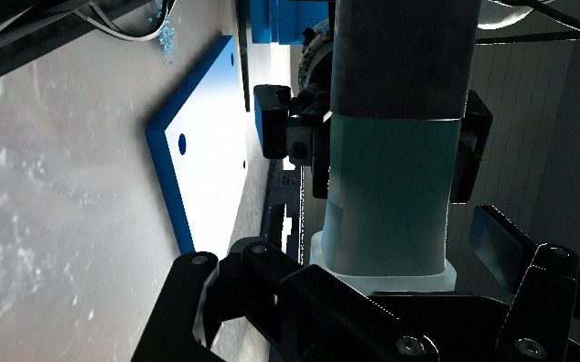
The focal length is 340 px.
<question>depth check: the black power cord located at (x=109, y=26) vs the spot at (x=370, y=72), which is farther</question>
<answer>My answer is the black power cord located at (x=109, y=26).</answer>
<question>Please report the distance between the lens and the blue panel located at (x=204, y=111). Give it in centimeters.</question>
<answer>Around 56.7 cm.</answer>
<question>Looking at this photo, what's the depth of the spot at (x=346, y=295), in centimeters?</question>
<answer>Roughly 8.6 cm.</answer>
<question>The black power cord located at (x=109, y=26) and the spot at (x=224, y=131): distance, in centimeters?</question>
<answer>37.8 cm or so.</answer>
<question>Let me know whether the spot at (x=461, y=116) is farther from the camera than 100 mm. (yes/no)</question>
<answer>yes</answer>
